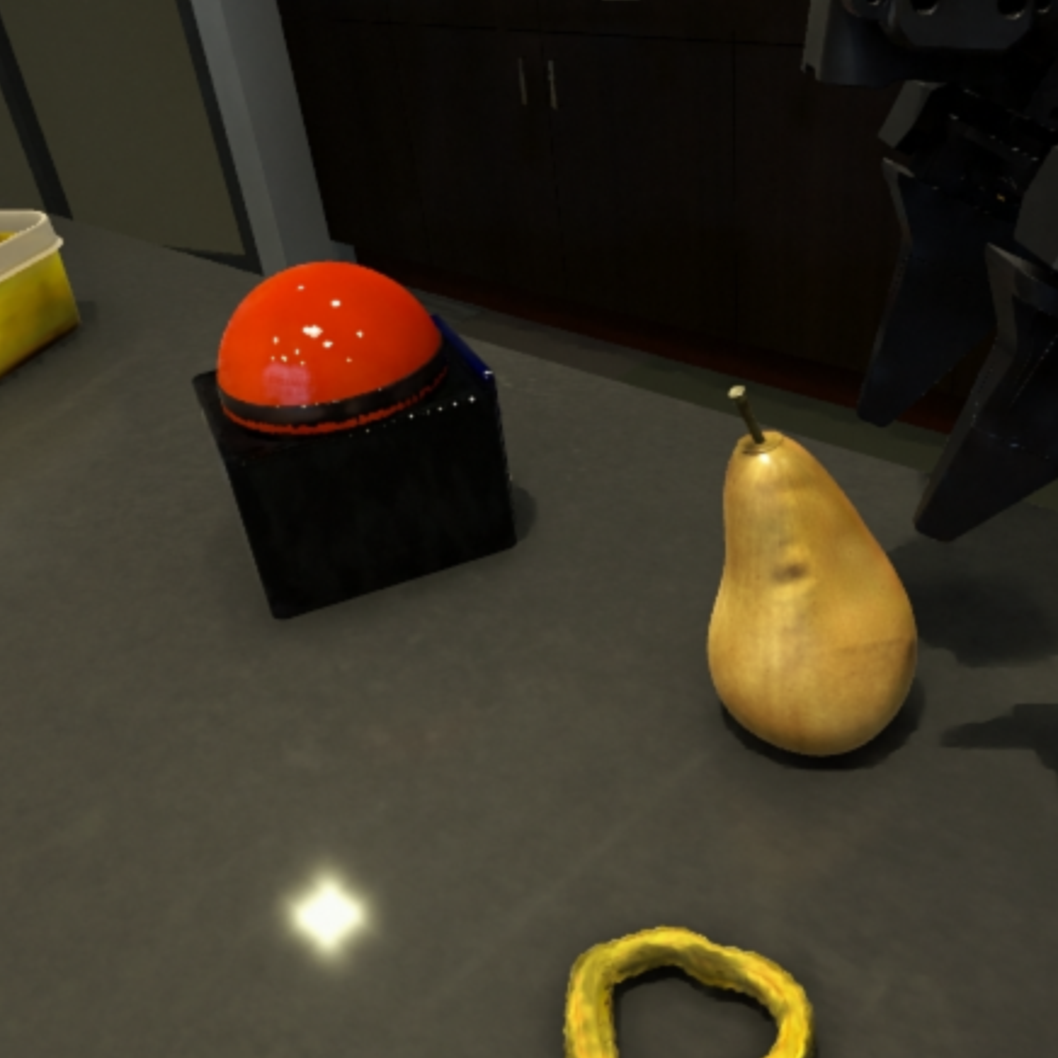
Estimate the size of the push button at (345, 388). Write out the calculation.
Actual size ≈ 12.8 cm
Edge pixels: (306, 264), (407, 582)
Apparent size = √((407 − 306)² + (582 − 264)²) = 334 px
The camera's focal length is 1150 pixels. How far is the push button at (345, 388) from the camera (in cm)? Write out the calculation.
Depth = focal length × actual size ÷ apparent size = 1150 × 12.8 ÷ 334 = 44.1 cm
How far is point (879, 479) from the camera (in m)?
0.496
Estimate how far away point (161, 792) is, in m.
0.389
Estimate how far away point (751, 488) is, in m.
0.334
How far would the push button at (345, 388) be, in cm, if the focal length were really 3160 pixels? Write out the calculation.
Depth = focal length × actual size ÷ apparent size = 3160 × 12.8 ÷ 334 = 121.1 cm
